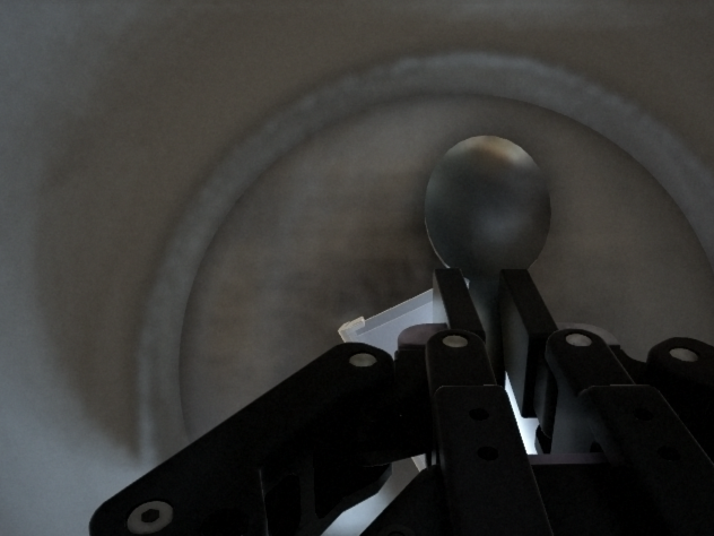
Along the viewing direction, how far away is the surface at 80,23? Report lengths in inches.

3.6 in.

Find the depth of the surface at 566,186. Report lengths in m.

0.207 m.

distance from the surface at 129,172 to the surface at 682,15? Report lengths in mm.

128 mm.

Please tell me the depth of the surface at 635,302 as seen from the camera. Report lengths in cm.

20.9 cm.

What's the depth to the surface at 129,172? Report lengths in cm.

14.7 cm.

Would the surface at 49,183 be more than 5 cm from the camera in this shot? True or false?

True.

